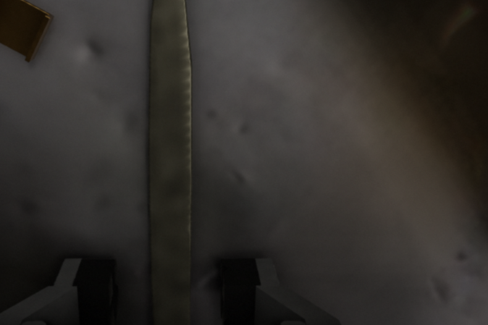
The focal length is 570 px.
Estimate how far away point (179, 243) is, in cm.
16.5
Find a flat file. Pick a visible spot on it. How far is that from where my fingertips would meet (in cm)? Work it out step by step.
Where the fingertips would meet: at (169, 277), depth ≈ 16.8 cm
Flat file: at (175, 201), depth ≈ 16.1 cm
Forward = object depth − fingertip depth = 16.1 − 16.8 = -0.7 cm
Right of the fingertips ≈ 0.2 cm
Down from the fingertips ≈ -2.3 cm
Total distance = √(forward² + right² + down²) = √((-0.7)² + 0.2² + (-2.3)²) = 2.4 cm
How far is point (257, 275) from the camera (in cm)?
15.2
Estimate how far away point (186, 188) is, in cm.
15.9
